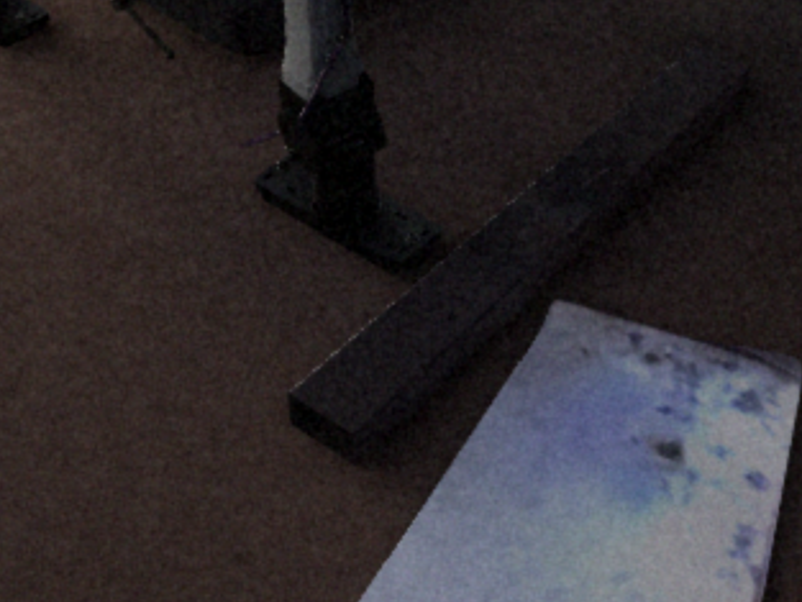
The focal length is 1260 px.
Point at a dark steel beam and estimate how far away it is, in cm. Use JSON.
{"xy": [700, 83], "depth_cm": 140.1}
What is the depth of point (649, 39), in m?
1.544
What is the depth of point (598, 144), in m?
1.310
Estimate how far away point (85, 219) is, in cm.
126.6
